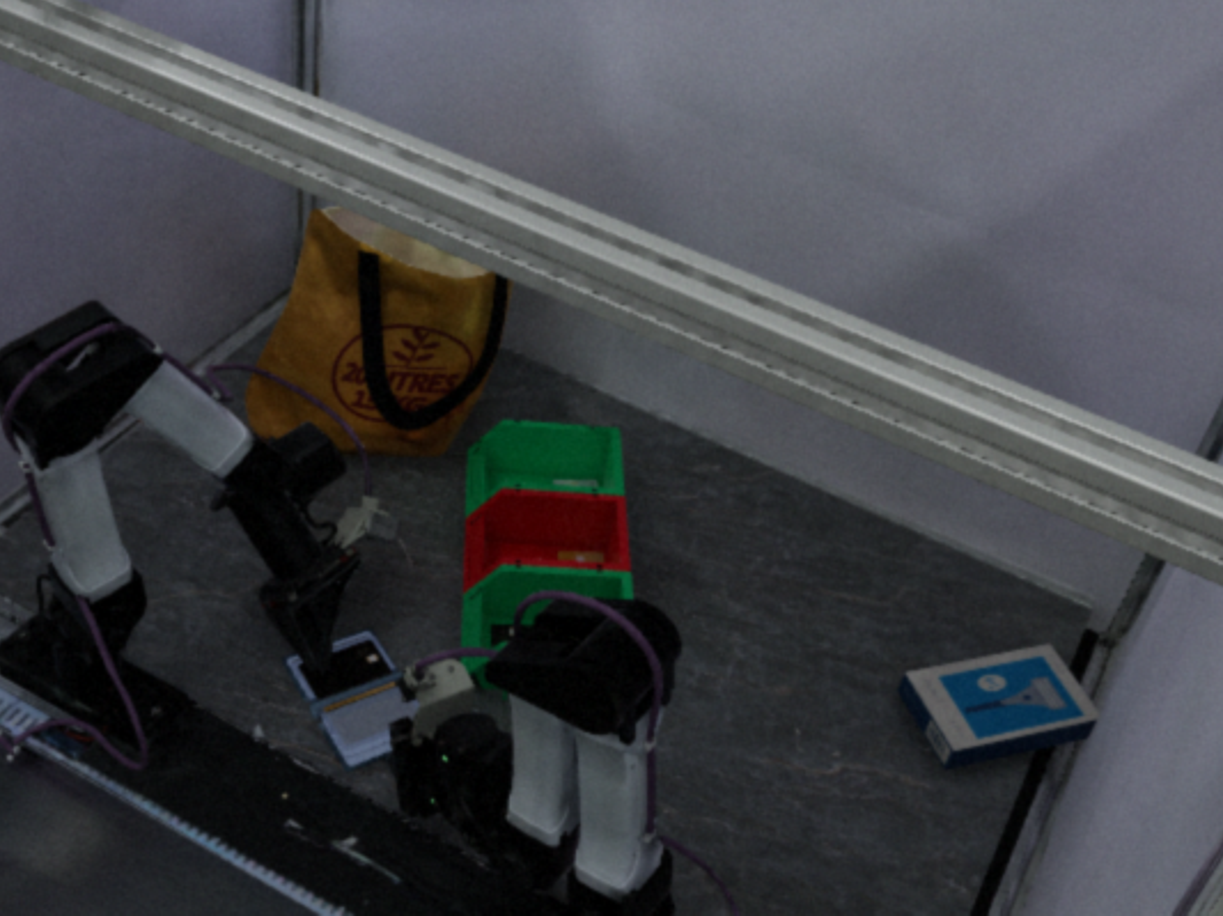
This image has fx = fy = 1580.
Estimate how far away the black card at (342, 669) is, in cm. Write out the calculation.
Actual size: about 8.2 cm
Opposite edges: (307, 683), (380, 656)
Size in pixels = sqrt((380 - 307)^2 + (683 - 656)^2) = 78 px
Depth = focal length * actual size / size in pixels = 1580 * 8.2 / 78 = 166.1 cm
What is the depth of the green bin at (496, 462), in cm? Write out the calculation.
Actual size: about 18.7 cm
Opposite edges: (466, 470), (621, 450)
Size in pixels = sqrt((621 - 466)^2 + (470 - 450)^2) = 156 px
Depth = focal length * actual size / size in pixels = 1580 * 18.7 / 156 = 189.4 cm
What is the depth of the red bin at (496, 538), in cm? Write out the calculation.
Actual size: about 18.3 cm
Opposite edges: (466, 542), (625, 522)
Size in pixels = sqrt((625 - 466)^2 + (542 - 522)^2) = 160 px
Depth = focal length * actual size / size in pixels = 1580 * 18.3 / 160 = 180.7 cm
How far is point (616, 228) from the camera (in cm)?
65.3
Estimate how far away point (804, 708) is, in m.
1.709
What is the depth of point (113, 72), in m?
0.716
